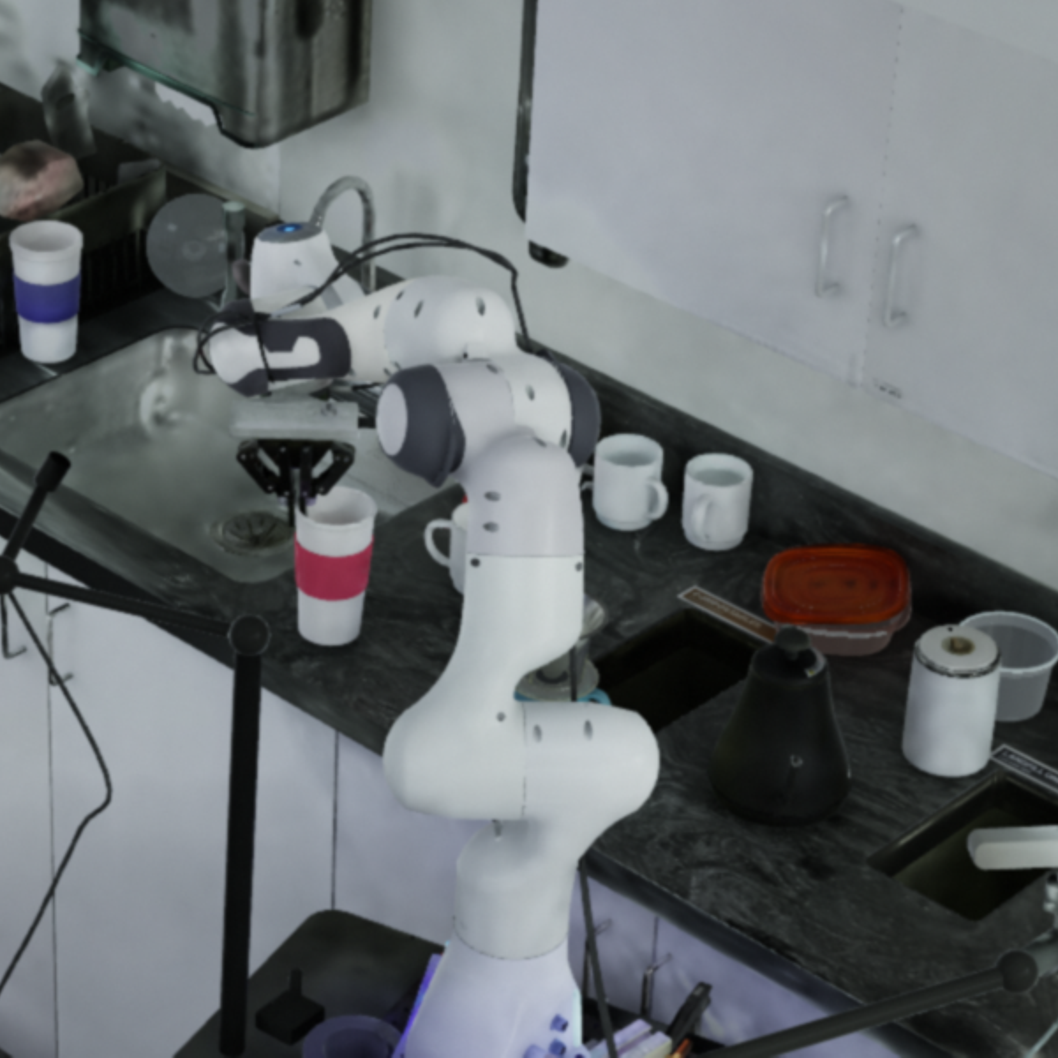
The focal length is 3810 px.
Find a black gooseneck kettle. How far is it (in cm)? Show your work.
Position in the image: (808, 783)
Endpoints: (717, 741), (846, 755)
Size in the image = √((846 - 717)² + (755 - 741)²) = 130 px
Actual size ≈ 13.4 cm
Distance = focal length · actual size / size in the image = 3810 · 13.4 / 130 = 392.7 cm
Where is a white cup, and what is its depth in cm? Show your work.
Position in the image: (332, 538)
Endpoints: (294, 566), (369, 566)
Size in the image = 369 - 294 = 75 px
Actual size ≈ 8.2 cm
Distance = focal length · actual size / size in the image = 3810 · 8.2 / 75 = 416.6 cm
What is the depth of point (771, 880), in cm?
388.3
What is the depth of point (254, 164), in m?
4.895
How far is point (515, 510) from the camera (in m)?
3.499
